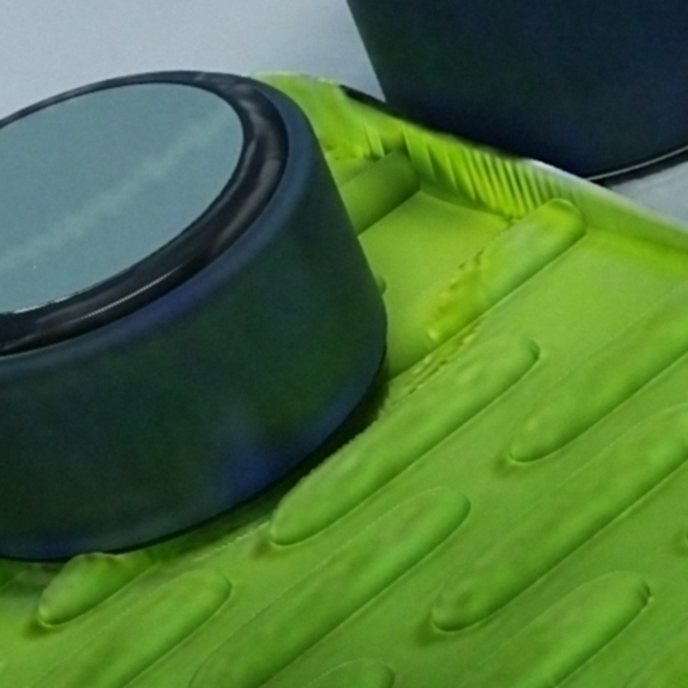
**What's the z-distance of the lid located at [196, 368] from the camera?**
16.2 inches

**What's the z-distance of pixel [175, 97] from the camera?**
17.4 inches

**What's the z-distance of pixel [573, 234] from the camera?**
17.7 inches

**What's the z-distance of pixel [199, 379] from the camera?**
16.2 inches

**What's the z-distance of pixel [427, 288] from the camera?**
17.9 inches

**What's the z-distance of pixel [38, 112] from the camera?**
17.8 inches

